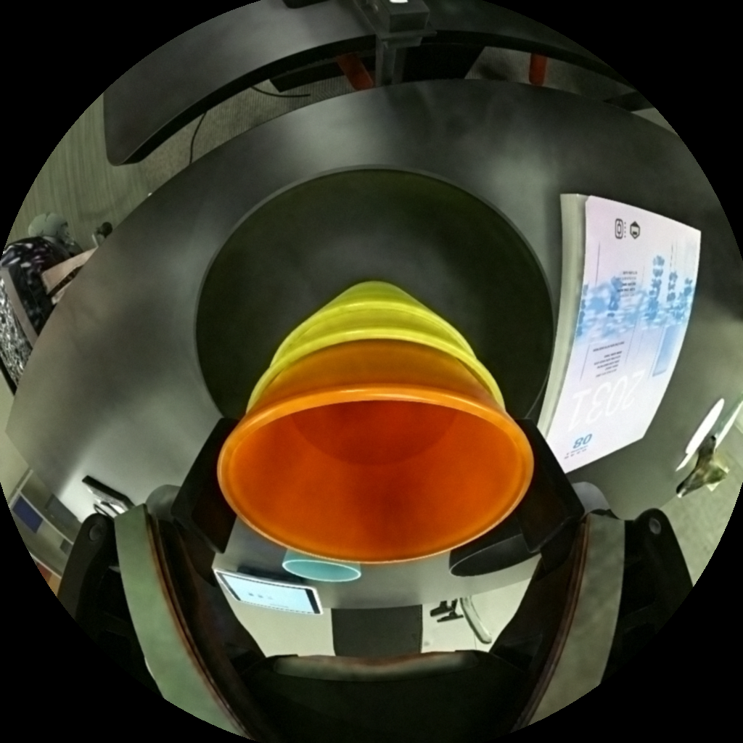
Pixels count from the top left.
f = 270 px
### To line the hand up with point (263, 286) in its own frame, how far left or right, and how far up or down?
left by 6.1 centimeters, up by 3.2 centimeters

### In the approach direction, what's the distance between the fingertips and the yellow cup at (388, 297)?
1.0 centimeters

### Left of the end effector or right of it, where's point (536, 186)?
right

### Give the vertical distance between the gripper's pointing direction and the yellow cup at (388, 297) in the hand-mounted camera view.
up by 4.0 centimeters

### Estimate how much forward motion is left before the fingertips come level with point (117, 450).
9.0 centimeters

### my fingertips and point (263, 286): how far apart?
9.7 centimeters

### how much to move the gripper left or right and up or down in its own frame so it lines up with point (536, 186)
right by 10.1 centimeters, up by 10.0 centimeters

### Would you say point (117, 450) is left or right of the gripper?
left

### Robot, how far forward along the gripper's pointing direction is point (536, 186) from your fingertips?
8.8 centimeters

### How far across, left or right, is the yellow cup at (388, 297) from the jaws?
right by 0.3 centimeters

